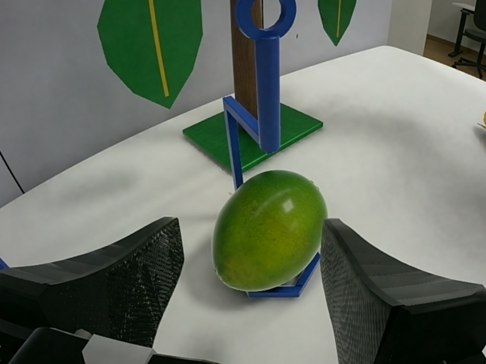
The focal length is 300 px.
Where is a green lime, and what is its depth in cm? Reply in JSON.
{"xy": [245, 230], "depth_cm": 15.6}
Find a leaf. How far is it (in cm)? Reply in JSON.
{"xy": [152, 17], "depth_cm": 17.0}
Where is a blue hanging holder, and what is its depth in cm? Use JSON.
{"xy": [266, 136], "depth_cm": 13.2}
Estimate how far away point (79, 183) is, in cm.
27.3
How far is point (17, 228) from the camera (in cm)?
21.7
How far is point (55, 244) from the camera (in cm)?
20.9
